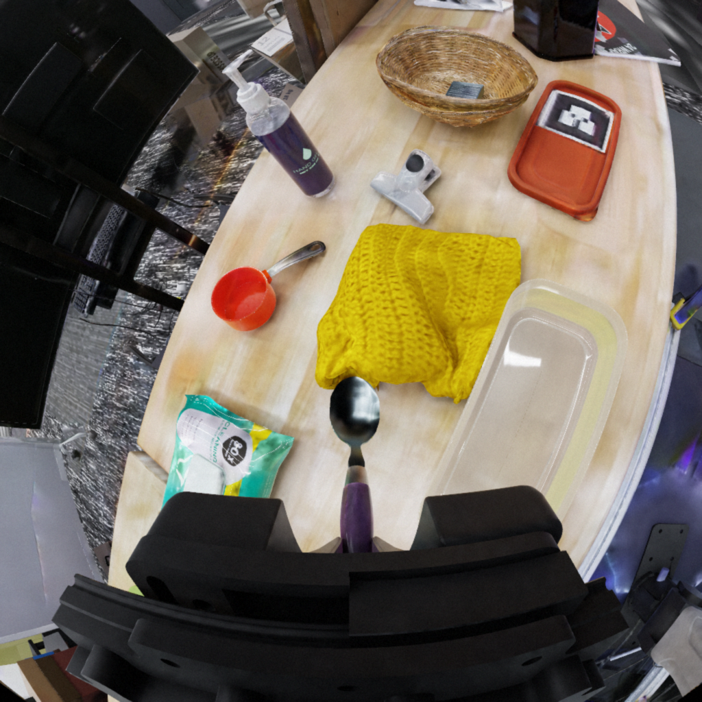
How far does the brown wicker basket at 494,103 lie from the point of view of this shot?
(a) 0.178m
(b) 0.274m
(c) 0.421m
(b)
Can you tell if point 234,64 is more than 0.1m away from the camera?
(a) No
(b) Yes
(b)
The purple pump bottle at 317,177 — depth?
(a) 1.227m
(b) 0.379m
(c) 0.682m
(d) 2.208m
(b)
